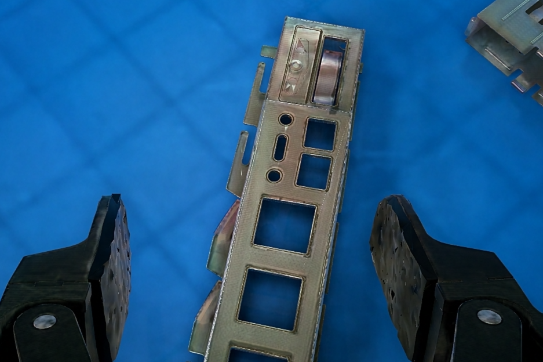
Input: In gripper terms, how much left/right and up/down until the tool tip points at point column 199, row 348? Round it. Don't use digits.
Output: One centimetre left and four centimetres down.
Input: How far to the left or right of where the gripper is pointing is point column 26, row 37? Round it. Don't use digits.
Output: Seven centimetres left.
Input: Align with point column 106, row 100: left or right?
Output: Left.
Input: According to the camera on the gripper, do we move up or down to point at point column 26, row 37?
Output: Up.
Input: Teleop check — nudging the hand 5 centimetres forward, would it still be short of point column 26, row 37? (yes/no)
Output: Yes.
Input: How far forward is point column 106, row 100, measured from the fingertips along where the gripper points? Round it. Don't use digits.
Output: Seven centimetres.
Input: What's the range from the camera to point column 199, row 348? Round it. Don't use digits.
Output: Nineteen centimetres.
